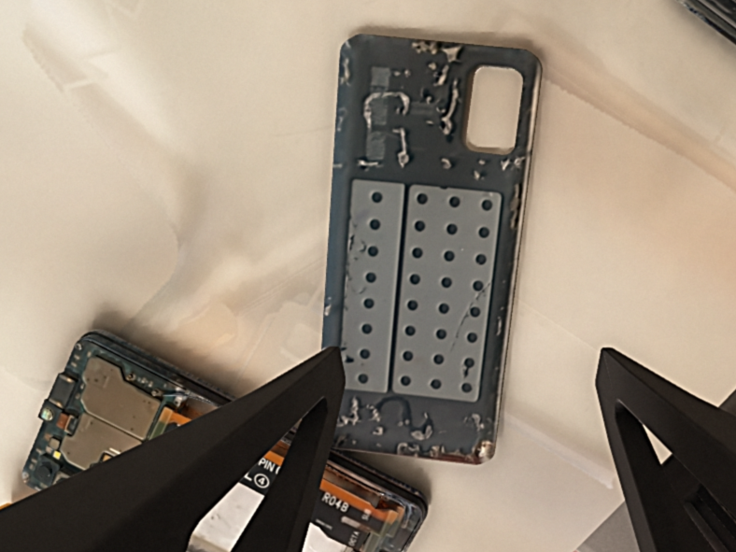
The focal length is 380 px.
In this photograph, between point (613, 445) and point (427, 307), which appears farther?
point (427, 307)

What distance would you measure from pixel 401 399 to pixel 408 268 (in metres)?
0.053

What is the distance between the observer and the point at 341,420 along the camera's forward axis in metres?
0.164

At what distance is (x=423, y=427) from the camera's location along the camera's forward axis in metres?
0.155

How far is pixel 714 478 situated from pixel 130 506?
3.26 inches

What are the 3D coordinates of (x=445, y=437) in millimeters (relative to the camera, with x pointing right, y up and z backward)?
(35, -65, -154)

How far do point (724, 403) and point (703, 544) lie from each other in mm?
770

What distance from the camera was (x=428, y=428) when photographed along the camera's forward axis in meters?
0.155

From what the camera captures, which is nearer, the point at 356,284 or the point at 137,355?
the point at 356,284

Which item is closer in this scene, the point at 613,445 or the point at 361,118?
the point at 613,445

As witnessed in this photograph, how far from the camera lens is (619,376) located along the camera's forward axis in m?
0.083

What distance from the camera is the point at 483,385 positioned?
14.6 centimetres

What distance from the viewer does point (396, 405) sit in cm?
15.7

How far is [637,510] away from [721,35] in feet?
0.501

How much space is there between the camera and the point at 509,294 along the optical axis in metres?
0.137

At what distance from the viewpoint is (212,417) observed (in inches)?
3.10

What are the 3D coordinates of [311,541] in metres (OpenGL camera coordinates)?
(-0.018, -0.110, -0.175)
